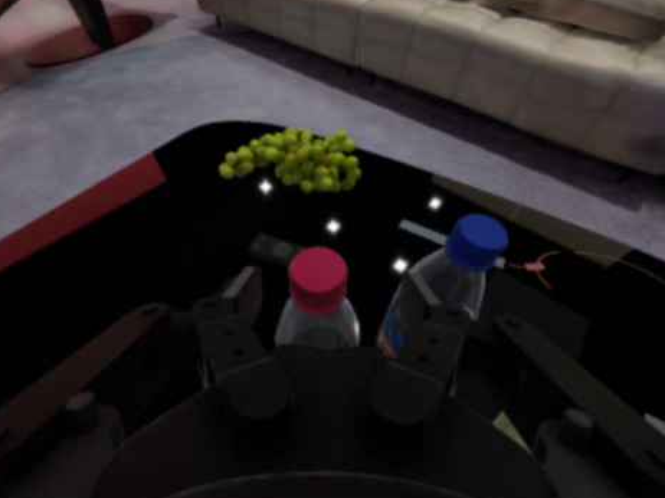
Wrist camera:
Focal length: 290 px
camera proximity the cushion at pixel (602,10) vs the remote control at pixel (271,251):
remote control
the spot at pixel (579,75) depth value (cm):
103.1
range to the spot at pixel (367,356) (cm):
8.3
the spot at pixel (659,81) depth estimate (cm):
93.8
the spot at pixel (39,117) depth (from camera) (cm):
130.0
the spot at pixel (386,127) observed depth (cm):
135.5
